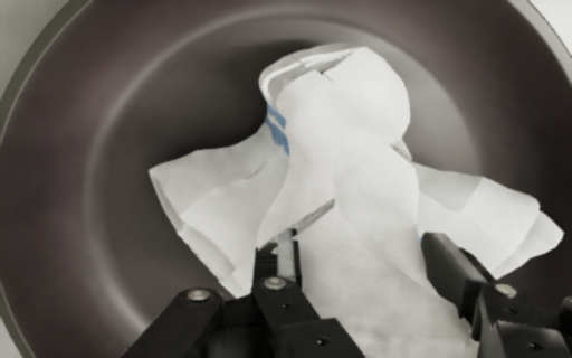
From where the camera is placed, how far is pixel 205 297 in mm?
112

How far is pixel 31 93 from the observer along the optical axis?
0.22 m

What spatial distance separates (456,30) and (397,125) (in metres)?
0.08

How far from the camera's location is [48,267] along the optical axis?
26.8 cm

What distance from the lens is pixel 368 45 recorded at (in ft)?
0.86

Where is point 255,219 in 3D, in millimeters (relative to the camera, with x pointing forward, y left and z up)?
(238, 15, -20)

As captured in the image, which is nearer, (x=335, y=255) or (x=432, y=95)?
(x=335, y=255)

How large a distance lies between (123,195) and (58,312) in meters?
0.07

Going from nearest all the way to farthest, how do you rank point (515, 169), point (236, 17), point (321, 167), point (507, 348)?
point (507, 348), point (321, 167), point (236, 17), point (515, 169)

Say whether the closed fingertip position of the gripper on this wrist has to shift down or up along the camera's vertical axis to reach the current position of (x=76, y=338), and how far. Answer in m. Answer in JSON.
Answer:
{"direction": "down", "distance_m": 0.066}

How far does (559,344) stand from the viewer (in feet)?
0.31

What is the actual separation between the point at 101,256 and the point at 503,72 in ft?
0.83

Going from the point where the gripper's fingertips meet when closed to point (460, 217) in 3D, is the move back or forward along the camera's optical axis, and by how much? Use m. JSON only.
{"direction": "forward", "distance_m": 0.048}

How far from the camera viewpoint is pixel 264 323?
0.355ft

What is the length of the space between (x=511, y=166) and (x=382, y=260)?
168 millimetres

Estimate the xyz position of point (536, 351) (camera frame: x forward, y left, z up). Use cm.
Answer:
(9.2, -4.8, -3.3)

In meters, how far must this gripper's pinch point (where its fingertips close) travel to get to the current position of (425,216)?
0.07

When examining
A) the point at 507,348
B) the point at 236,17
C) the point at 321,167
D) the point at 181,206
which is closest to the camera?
the point at 507,348

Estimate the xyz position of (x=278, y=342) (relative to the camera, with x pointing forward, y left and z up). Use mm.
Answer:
(98, 1, -34)

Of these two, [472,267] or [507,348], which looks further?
[472,267]

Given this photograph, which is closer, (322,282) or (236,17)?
(322,282)

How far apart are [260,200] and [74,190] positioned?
0.11 m

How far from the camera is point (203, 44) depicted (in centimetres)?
26.0

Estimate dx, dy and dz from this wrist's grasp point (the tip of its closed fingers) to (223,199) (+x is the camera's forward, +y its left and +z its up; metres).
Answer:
(0.066, 0.055, 0.016)

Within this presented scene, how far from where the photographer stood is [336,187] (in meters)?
0.17

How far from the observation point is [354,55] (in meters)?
0.22

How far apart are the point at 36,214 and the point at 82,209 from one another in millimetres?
27
